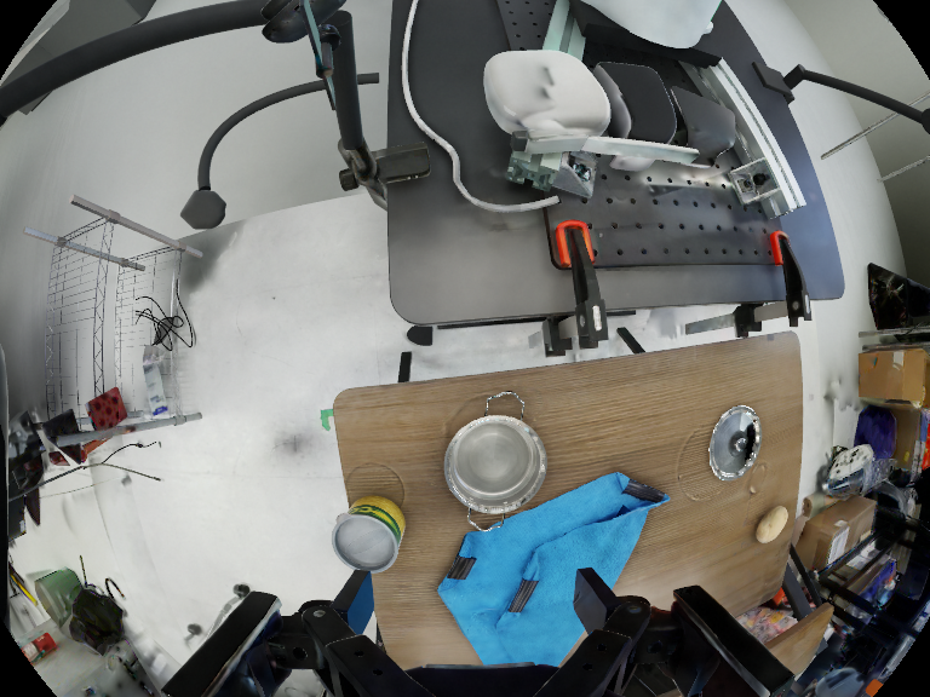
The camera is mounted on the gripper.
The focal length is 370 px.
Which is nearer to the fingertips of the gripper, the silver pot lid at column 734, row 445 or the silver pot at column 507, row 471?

The silver pot

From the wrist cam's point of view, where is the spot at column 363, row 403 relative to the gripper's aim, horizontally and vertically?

Left 0.109 m, up 0.075 m

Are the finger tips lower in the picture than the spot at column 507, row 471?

Yes

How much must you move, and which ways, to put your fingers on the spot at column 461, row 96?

Left 0.008 m, up 0.382 m, forward 0.125 m

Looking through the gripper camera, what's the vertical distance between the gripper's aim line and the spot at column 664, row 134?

Up 0.297 m

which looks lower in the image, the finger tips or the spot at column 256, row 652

The spot at column 256, row 652

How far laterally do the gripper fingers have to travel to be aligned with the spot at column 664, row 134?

Right 0.166 m

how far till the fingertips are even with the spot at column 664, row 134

Around 0.065 m

